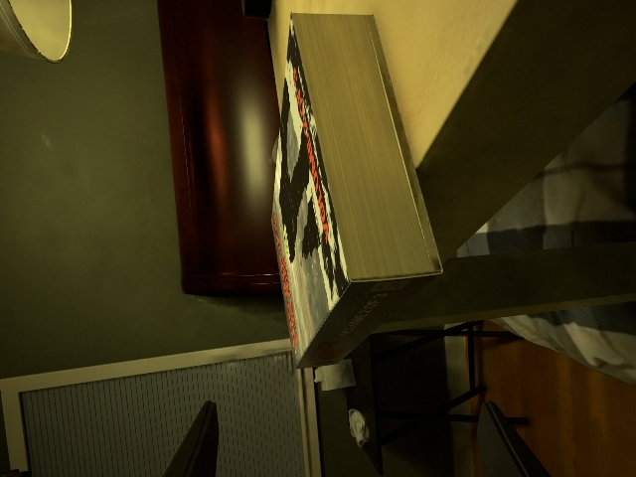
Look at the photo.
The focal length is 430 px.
The distance between the lens and the folding tray table located at (363, 388) is 170.1cm.
The camera sees point (232, 219) at a depth of 160.5cm.
The Euclidean distance from the folding tray table located at (363, 388) to the thick paperback book located at (338, 152) measures 169.3cm.
